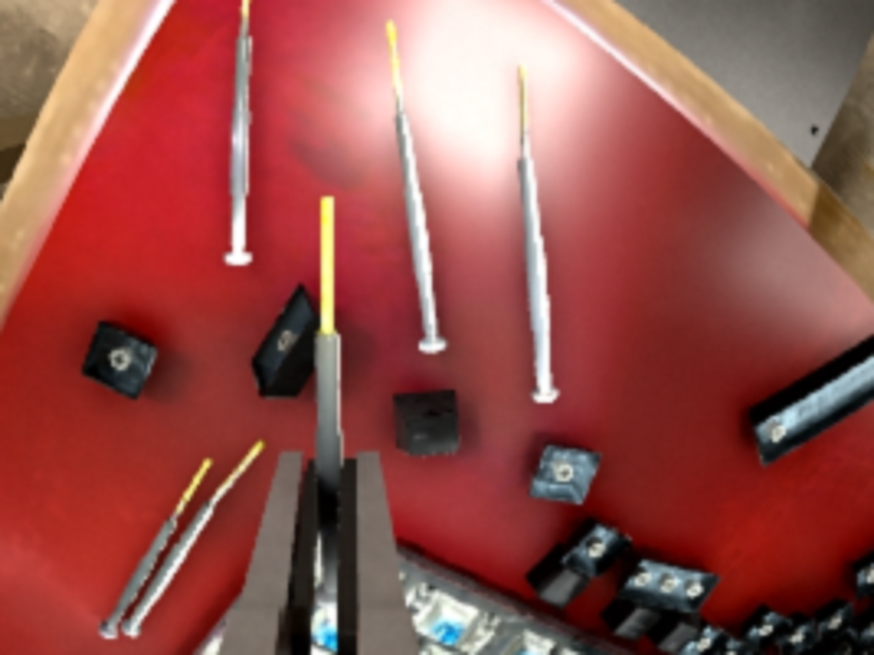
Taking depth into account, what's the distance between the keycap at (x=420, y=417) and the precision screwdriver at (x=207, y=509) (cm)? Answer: 7
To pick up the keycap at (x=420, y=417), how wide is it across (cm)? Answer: 2
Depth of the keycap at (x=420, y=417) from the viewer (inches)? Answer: 7
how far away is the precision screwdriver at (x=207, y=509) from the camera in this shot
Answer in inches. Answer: 8
